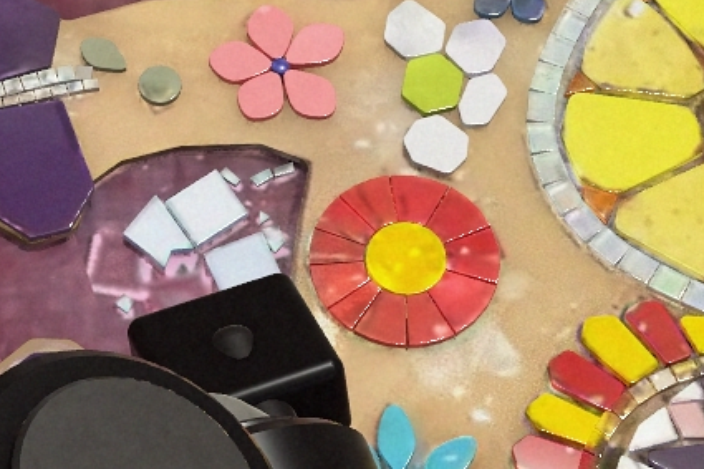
How wide does the white tile near (154, 234) measure, in m? Tell me briefly.
Somewhere near 0.015 m.
From this vantage point, how far off is the white tile near (154, 234), in m? Tell me briefly.
It's roughly 0.920 m from the lens.
